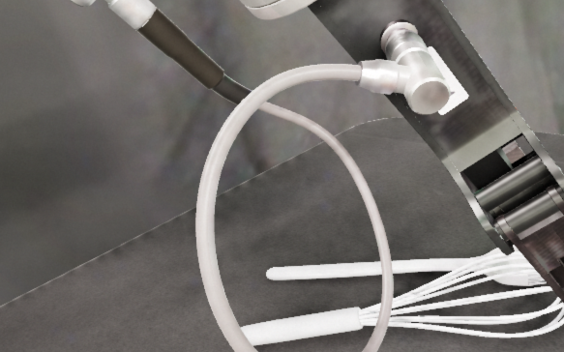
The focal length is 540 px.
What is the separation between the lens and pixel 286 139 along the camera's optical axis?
751 millimetres

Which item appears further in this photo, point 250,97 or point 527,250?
point 527,250

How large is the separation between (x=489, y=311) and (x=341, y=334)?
0.086 m

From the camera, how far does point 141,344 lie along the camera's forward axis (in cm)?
36.6

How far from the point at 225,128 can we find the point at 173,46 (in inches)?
2.28

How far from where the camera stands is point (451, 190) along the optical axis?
0.451 m

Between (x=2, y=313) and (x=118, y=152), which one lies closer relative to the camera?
(x=2, y=313)

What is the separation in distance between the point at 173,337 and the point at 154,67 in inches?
15.52

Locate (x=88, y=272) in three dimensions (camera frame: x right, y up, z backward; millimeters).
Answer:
(-169, -84, -485)

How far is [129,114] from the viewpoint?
2.196 ft

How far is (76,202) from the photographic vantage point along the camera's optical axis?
66.7 centimetres

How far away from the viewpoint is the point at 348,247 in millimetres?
411

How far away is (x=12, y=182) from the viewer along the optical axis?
2.065 ft

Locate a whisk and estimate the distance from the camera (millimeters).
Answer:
[269, 334], 323 millimeters

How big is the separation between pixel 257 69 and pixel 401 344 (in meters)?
0.483

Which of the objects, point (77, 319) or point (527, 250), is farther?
point (77, 319)

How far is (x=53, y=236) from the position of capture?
663 millimetres

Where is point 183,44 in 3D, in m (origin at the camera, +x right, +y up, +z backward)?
(-0.027, 0.036, -0.152)

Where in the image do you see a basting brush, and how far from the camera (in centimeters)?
[356,267], 36.9 centimeters
